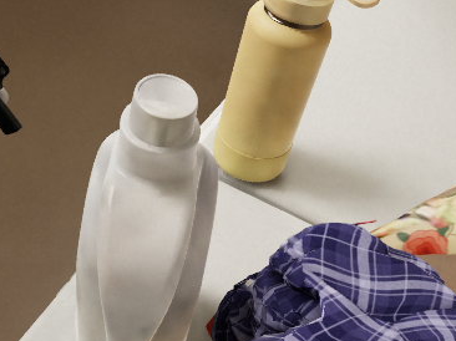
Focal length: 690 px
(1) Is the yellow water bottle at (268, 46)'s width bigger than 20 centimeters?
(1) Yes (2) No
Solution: (2) No
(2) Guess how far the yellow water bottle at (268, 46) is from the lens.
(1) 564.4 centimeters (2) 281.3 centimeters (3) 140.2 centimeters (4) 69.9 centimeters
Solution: (4) 69.9 centimeters
